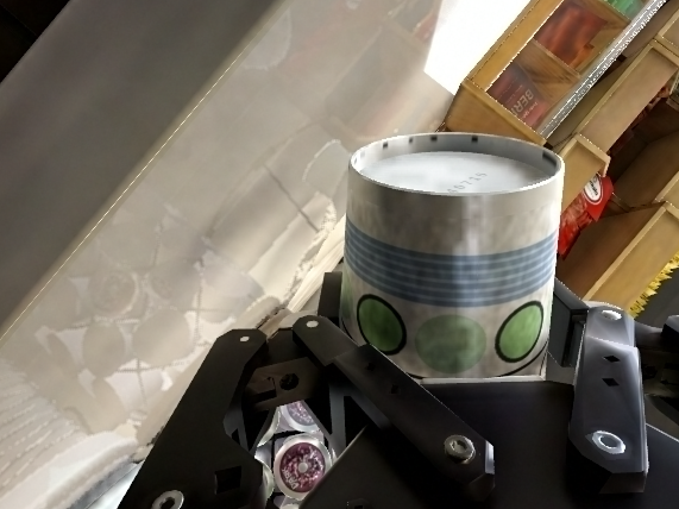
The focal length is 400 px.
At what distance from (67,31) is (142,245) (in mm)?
51

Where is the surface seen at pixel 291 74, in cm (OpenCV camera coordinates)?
(-1.3, -4.8, 10.5)

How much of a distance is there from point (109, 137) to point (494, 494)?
0.10 meters

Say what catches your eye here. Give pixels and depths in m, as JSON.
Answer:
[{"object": "sweetener packets", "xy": [665, 270], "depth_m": 0.469}]

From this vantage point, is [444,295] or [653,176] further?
[653,176]

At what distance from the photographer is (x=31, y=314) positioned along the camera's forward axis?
8.9cm

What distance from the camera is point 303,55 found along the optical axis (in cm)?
10.3

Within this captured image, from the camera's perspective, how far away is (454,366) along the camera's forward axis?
0.11 m

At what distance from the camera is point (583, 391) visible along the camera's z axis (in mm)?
80

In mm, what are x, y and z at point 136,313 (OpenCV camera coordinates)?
(-68, 19, 135)

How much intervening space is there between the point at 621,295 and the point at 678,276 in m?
0.29

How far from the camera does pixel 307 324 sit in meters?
0.12

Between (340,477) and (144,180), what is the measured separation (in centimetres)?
7.2

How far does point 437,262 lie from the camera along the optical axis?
0.10 meters

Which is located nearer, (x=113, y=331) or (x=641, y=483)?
(x=641, y=483)

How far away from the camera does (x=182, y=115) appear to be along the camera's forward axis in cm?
8.4

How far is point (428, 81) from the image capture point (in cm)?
25.1

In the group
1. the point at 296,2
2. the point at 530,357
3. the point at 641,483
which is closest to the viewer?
the point at 641,483
